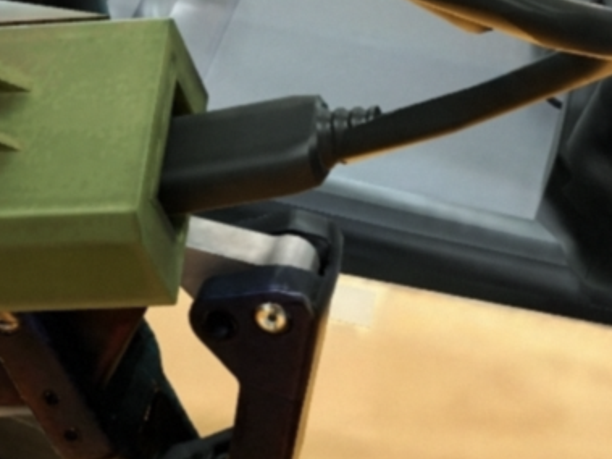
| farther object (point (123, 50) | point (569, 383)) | point (569, 383) |
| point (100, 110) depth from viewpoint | 34cm |
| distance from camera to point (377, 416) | 69cm |
